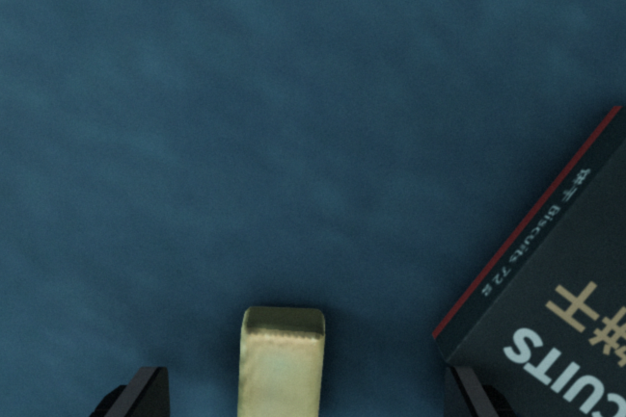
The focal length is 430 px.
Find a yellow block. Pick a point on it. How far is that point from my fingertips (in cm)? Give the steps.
Where the fingertips would meet: pixel (307, 381), depth ≈ 13.9 cm
Yellow block: pixel (289, 390), depth ≈ 13.3 cm
Forward = object depth − fingertip depth = 13.3 − 13.9 = -0.6 cm
Right of the fingertips ≈ -0.5 cm
Down from the fingertips ≈ -0.1 cm
Distance = √(forward² + right² + down²) = √((-0.6)² + (-0.5)² + (-0.1)²) = 0.8 cm
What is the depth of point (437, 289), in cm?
14.7
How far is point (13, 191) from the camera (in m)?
0.14
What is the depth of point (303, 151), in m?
0.14
